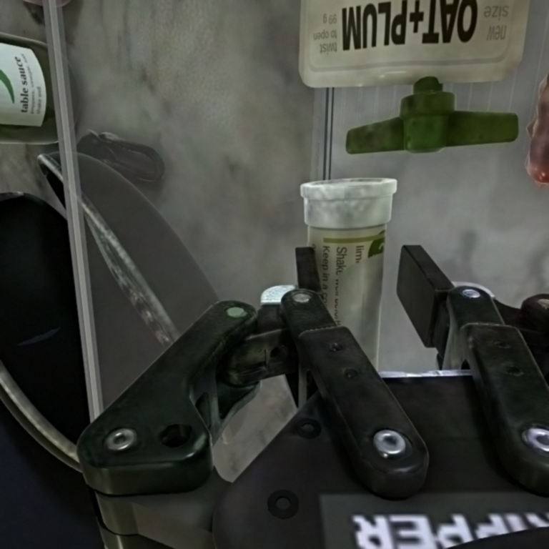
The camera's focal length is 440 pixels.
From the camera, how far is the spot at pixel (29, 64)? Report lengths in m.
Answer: 0.205 meters
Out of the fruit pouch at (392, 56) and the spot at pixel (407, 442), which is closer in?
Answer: the spot at pixel (407, 442)
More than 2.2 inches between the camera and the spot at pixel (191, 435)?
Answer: yes
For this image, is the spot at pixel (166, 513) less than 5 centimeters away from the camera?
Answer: no
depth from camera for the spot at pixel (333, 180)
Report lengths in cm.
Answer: 17.4 centimeters
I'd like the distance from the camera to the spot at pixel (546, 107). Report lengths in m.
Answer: 0.130 meters
